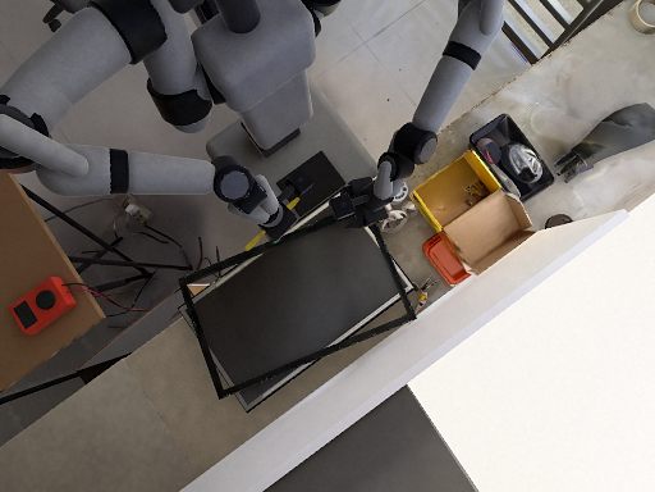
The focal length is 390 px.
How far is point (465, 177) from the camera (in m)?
0.967
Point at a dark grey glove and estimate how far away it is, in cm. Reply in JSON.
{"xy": [624, 133], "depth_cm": 94.5}
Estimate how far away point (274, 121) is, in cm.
88.8
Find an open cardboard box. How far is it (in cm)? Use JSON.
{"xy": [467, 205], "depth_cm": 96.0}
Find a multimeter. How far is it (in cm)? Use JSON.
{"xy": [40, 309], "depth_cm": 92.6}
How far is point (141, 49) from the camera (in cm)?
53.8
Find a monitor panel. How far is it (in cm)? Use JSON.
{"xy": [323, 288], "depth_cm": 90.1}
